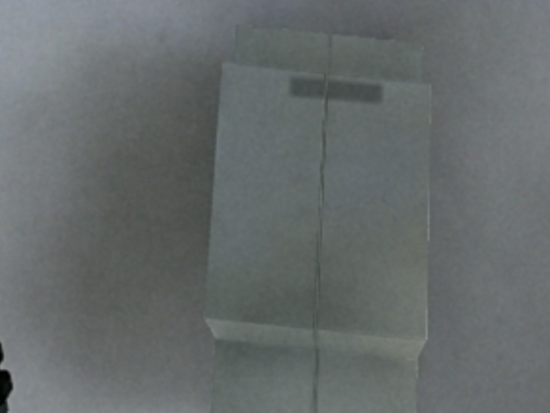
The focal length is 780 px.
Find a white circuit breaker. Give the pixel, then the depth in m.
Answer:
(281, 253), 0.115 m

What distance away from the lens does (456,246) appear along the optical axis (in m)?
0.16

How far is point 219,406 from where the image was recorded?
0.405 feet

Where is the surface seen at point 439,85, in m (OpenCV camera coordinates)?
(0.037, -0.027, 0.171)

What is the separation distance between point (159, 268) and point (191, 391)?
26 mm

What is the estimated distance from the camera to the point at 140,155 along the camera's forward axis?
17.3cm

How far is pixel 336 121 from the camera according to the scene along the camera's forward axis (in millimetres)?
118

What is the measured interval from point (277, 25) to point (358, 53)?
0.155 feet

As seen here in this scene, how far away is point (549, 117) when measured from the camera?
0.550 ft

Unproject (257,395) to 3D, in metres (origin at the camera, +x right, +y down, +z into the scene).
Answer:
(-0.003, 0.030, 0.123)

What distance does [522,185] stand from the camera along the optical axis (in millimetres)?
165

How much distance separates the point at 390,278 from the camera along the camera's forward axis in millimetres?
113

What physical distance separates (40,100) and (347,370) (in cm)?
9.6

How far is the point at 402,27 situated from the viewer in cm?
17.4

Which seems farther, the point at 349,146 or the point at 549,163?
the point at 549,163

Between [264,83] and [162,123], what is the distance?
0.191ft
